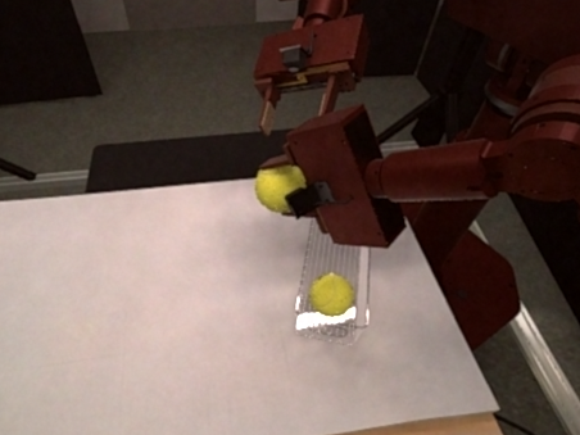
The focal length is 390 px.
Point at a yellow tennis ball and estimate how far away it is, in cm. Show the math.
Position in the image: (327, 299)
Endpoints: (315, 279), (347, 311)
Size in the image = √((347 − 315)² + (311 − 279)²) = 45 px
Actual size ≈ 6.5 cm
Distance = focal length × actual size / size in the image = 390 × 6.5 / 45 = 56.3 cm
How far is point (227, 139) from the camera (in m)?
1.17
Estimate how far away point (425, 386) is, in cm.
54.7
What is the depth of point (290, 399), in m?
0.54
